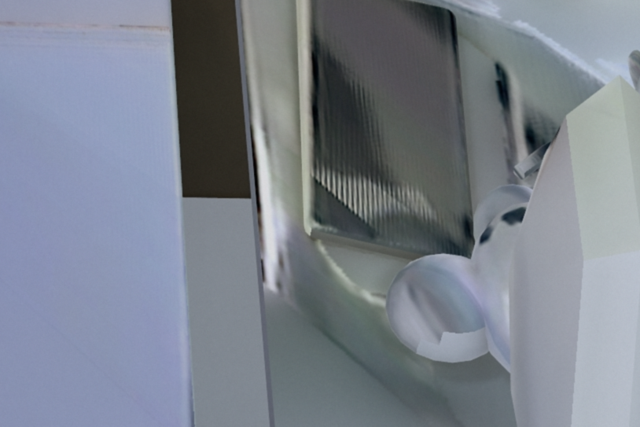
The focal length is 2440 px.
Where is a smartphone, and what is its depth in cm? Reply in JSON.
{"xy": [402, 129], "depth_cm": 122.0}
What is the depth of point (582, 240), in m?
1.036
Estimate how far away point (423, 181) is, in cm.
120.1
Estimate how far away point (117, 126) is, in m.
1.321
